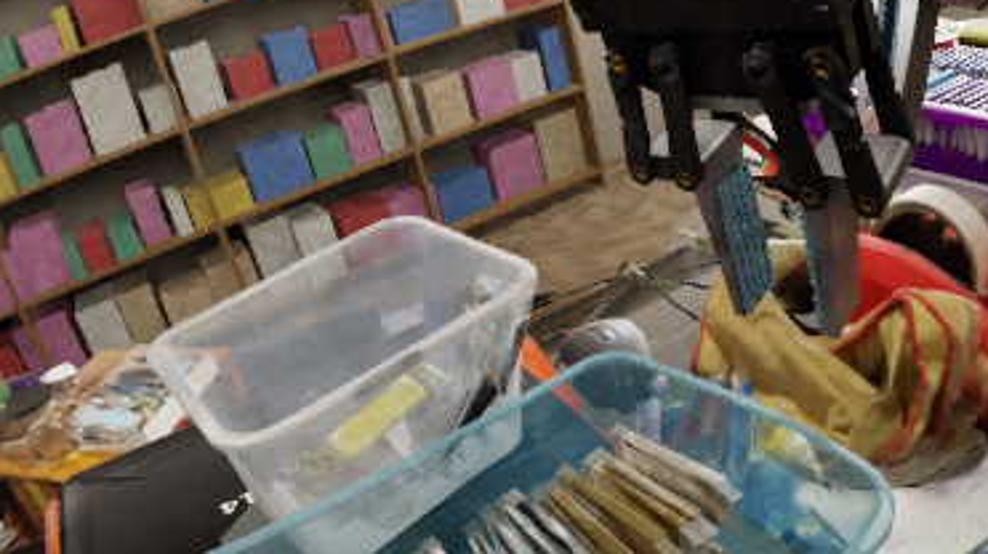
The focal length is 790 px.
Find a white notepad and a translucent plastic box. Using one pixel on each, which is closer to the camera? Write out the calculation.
White notepad: at (925, 526), depth ≈ 33.7 cm
Translucent plastic box: at (310, 355), depth ≈ 50.4 cm
Comparison: 33.7 < 50.4
Closer: white notepad
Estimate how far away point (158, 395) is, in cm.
151.1
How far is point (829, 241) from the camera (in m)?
0.235
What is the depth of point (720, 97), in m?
0.235
